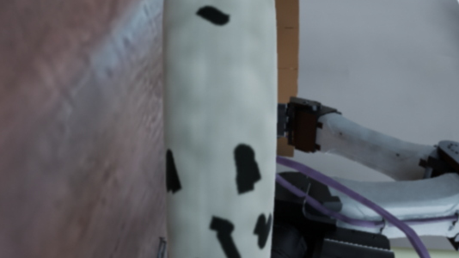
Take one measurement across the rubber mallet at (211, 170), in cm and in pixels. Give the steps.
Real size: about 2.6 cm
Edges: (164, 170), (275, 170)
Size in pixels = 275 - 164 = 111 px
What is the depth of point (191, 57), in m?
0.07
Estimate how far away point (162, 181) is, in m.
0.22
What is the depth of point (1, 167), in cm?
9.1
